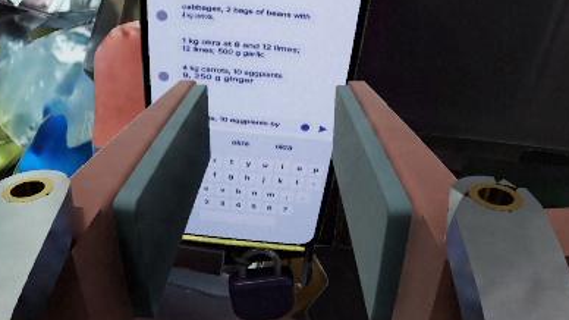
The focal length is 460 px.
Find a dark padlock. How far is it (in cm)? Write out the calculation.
Position in the image: (255, 291)
Endpoints: (229, 285), (294, 285)
Size in the image = 294 - 229 = 65 px
True size ≈ 3.2 cm
Distance from the camera = focal length × true size / size in the image = 460 × 3.2 / 65 = 22.6 cm
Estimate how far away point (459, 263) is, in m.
0.035
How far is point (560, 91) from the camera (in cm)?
16.7
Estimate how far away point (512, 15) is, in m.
0.147
